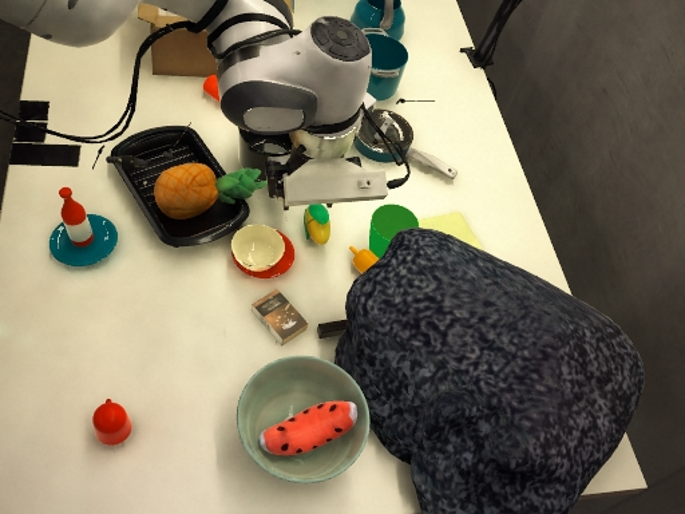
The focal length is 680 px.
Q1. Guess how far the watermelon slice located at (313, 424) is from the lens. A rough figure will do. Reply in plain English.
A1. The estimated depth of the watermelon slice located at (313, 424) from the camera is 87 centimetres.

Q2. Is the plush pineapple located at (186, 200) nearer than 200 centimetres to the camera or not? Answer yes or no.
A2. yes

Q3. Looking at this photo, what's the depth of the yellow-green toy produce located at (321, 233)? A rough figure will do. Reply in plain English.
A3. The distance between the camera and the yellow-green toy produce located at (321, 233) comes out to 108 centimetres.

